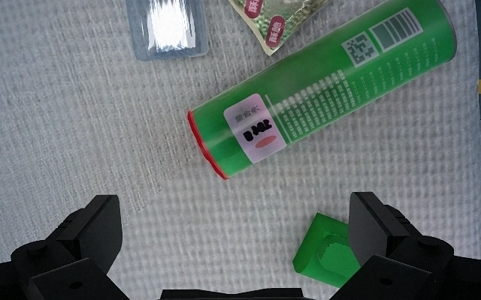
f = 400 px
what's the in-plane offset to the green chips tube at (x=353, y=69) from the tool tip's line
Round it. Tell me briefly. 9 cm right and 4 cm up.
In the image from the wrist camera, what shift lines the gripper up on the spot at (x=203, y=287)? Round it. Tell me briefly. Shift it 3 cm left and 18 cm down.
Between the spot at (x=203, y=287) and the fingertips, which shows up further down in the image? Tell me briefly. In the image, the spot at (x=203, y=287) appears further down.
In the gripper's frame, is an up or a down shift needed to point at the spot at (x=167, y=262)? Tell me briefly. The gripper should go down.
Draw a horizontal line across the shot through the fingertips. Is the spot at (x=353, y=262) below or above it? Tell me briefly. In the shot, the spot at (x=353, y=262) is below the fingertips.
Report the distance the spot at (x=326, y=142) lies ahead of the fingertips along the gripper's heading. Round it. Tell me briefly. Something like 22 cm.
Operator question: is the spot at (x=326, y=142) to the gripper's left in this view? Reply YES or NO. NO
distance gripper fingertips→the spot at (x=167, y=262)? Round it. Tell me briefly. Approximately 27 cm.
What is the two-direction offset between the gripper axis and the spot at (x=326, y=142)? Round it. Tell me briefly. Move the gripper 8 cm right and 3 cm down.
